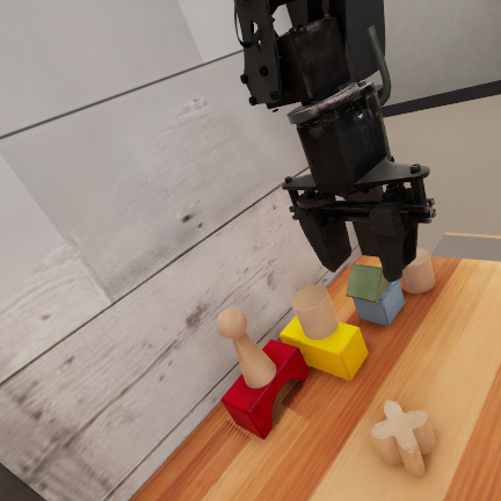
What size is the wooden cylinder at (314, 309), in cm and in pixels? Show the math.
True size ~ 4.0 cm
Opposite edges: (305, 287), (326, 337)
Size in the image = sqrt((326 - 305)**2 + (337 - 287)**2) = 54 px
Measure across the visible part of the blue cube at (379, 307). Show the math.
True size ~ 4.1 cm
Opposite edges: (358, 317), (403, 298)
Size in the image = sqrt((403 - 358)**2 + (317 - 298)**2) = 49 px
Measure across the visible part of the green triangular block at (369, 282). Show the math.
True size ~ 3.2 cm
Opposite edges: (349, 278), (388, 287)
Size in the image = sqrt((388 - 349)**2 + (287 - 278)**2) = 40 px
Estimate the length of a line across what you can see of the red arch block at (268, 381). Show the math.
True size ~ 6.7 cm
Opposite edges: (238, 425), (293, 345)
Size in the image = sqrt((293 - 238)**2 + (425 - 345)**2) = 97 px
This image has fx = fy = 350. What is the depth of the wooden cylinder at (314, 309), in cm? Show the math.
Distance from the camera = focal length * true size / size in the image = 350 * 4.0 / 54 = 25.9 cm
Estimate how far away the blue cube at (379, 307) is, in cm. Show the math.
Distance from the camera = focal length * true size / size in the image = 350 * 4.1 / 49 = 29.3 cm
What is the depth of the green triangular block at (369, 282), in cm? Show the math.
Distance from the camera = focal length * true size / size in the image = 350 * 3.2 / 40 = 28.0 cm
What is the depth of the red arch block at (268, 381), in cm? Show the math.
Distance from the camera = focal length * true size / size in the image = 350 * 6.7 / 97 = 24.2 cm
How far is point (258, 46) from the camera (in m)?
0.175
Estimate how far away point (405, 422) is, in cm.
19.1
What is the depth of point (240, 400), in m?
0.240
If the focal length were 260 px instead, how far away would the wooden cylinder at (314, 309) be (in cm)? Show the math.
Distance from the camera = focal length * true size / size in the image = 260 * 4.0 / 54 = 19.3 cm
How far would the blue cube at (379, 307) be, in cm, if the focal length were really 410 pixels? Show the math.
Distance from the camera = focal length * true size / size in the image = 410 * 4.1 / 49 = 34.3 cm
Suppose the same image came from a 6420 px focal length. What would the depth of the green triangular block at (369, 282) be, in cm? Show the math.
Distance from the camera = focal length * true size / size in the image = 6420 * 3.2 / 40 = 513.6 cm
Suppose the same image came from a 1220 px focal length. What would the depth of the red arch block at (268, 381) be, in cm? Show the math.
Distance from the camera = focal length * true size / size in the image = 1220 * 6.7 / 97 = 84.3 cm
